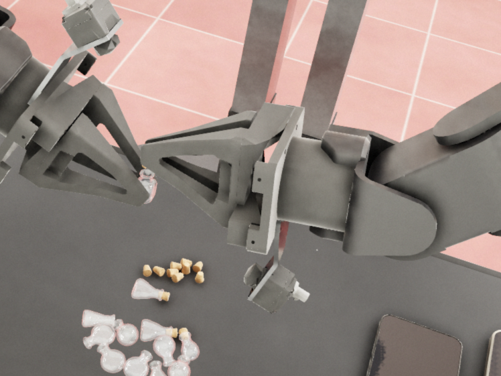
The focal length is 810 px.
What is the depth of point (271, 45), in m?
1.064
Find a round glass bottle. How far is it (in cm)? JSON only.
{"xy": [177, 372], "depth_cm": 63.3}
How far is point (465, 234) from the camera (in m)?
0.495
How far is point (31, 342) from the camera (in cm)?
65.2
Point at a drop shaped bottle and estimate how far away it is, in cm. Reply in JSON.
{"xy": [192, 348], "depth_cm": 65.5}
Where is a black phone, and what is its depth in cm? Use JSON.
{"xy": [412, 350], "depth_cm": 69.6}
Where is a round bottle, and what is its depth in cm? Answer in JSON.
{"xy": [97, 337], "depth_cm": 65.4}
